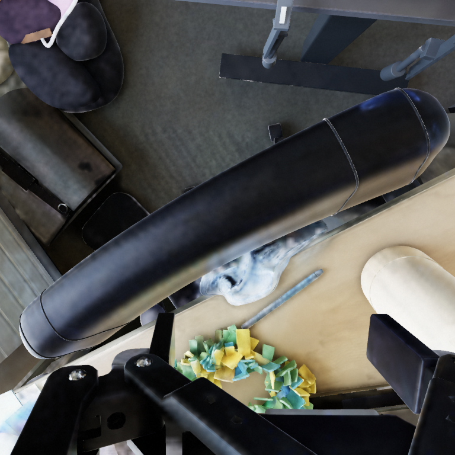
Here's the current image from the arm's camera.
how far sideways is the black office chair at 389,153 from the tool tip In the left-right direction, the black office chair at 389,153 is displaced from the claw by 0.130 m to the right.
You're trying to reach the pen. Move left or right? Measured against the claw, the pen lies right.
whats the distance gripper tips -> the spot at pixel 51,298 Measured at the fingertips, my distance to the spot at pixel 51,298 is 0.291 m.
How far away is the spot at pixel 103,336 from the hand's fingertips? From the fingertips, the distance to the spot at pixel 103,336 comes to 0.362 m.
In the wrist image, what vertical offset does the black office chair at 389,153 have from the end effector's pointing axis? In the tool frame, the up-or-down offset from the tool line to the black office chair at 389,153 is 0.081 m up.
Work out how the tool tip must move in its own frame to touch the spot at pixel 203,334. Along the gripper's own axes, the spot at pixel 203,334 is offset from the fingertips by 0.023 m to the left, 0.186 m down and 0.347 m forward.
Still short of the pen after the jaws advance 0.1 m straight ahead? True or false? true
